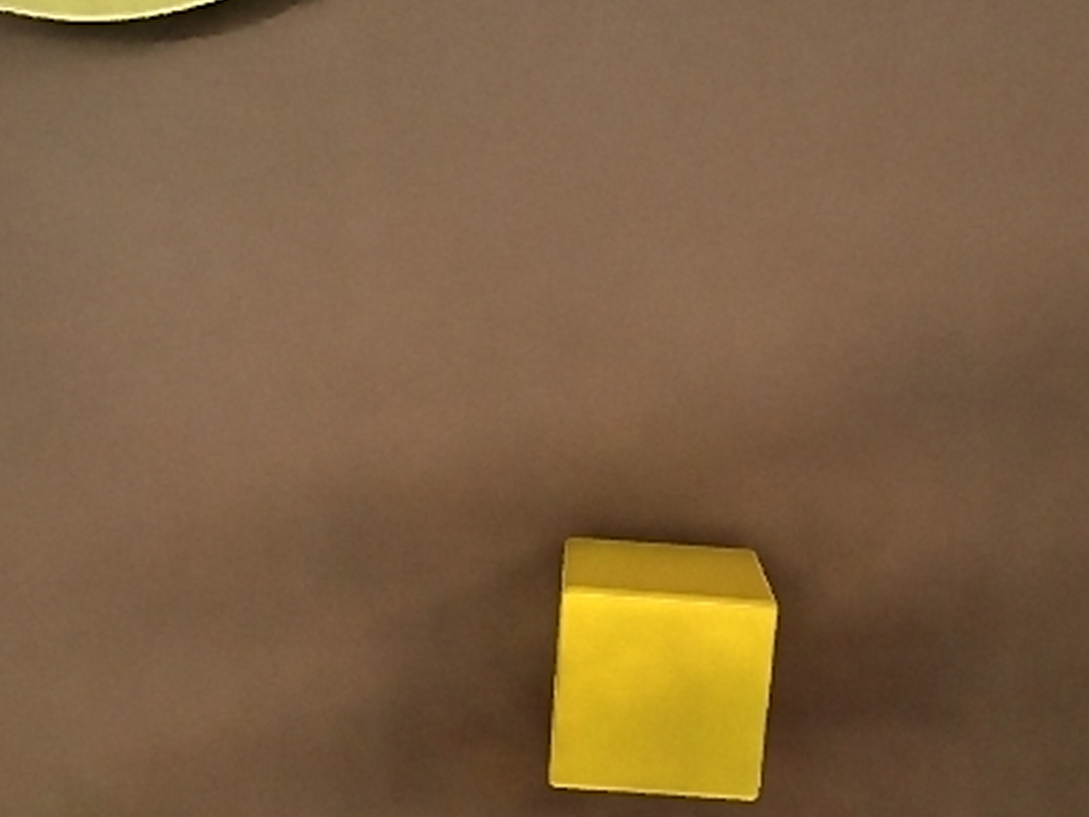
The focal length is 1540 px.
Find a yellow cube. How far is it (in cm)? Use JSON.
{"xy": [670, 718], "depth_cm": 35.5}
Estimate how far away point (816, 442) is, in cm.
39.0
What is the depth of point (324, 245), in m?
0.379
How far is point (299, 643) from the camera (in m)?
0.403
